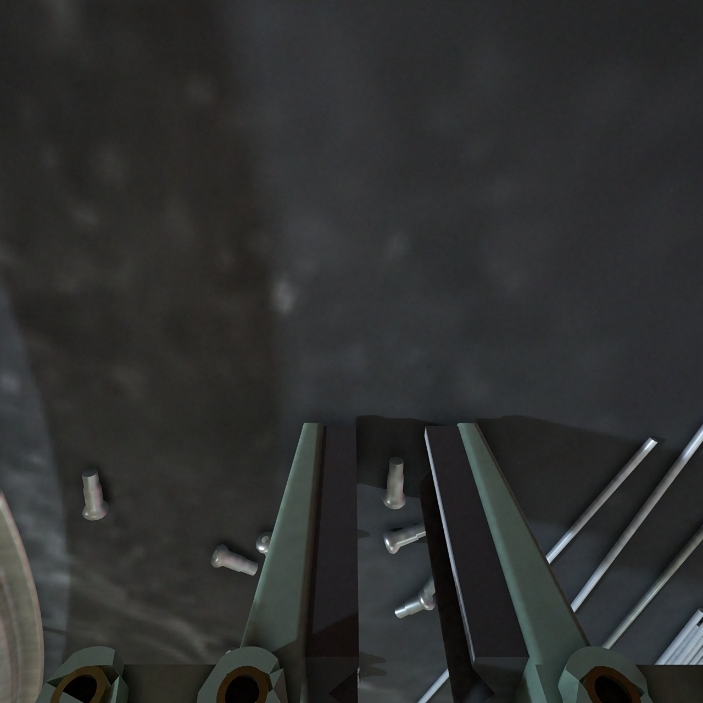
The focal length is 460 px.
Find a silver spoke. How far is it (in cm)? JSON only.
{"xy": [653, 588], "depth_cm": 14.2}
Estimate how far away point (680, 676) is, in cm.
6.0
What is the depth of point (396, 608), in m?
0.146
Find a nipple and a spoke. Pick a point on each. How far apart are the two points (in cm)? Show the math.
Nipple: pixel (395, 499), depth ≈ 11.9 cm
Spoke: pixel (633, 462), depth ≈ 11.8 cm
Offset in the image plane ≈ 6.2 cm
Depth offset = 11.9 - 11.8 = 0.1 cm
Total distance = sqrt(offset in the image plane^2 + depth offset^2) = sqrt(6.2^2 + 0.1^2) = 6.2 cm
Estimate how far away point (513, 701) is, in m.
0.070
